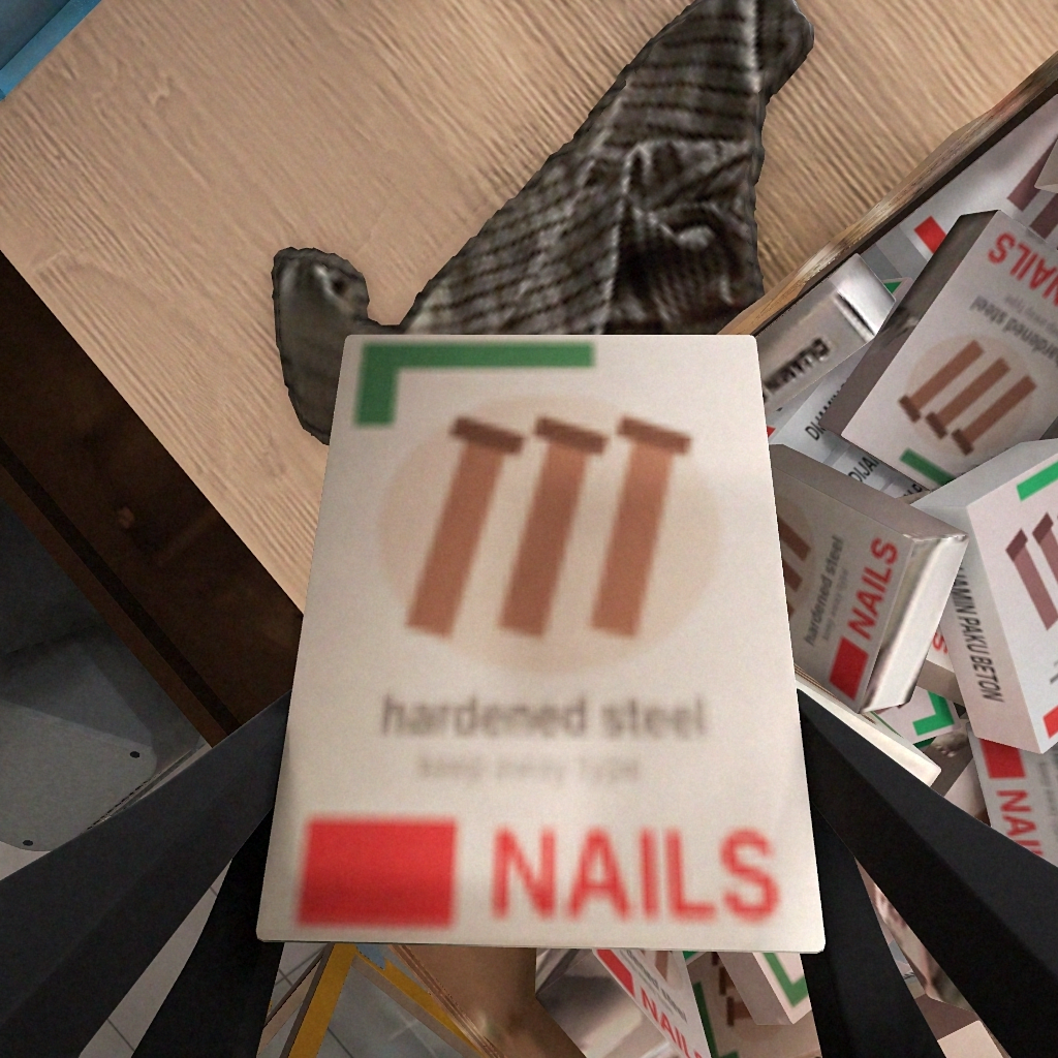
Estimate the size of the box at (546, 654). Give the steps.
True size ≈ 8.7 cm
Edges: (540, 947), (553, 334)
Apparent size = sqrt((553 - 540)^2 + (947 - 334)^2) = 613 px
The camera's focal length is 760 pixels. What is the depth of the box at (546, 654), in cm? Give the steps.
Depth = focal length * true size / apparent size = 760 * 8.7 / 613 = 10.8 cm
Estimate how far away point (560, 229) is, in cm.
40.2
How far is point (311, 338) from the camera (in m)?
0.419
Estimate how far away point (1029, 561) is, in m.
0.254
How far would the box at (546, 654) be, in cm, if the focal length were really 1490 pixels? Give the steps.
Depth = focal length * true size / apparent size = 1490 * 8.7 / 613 = 21.1 cm
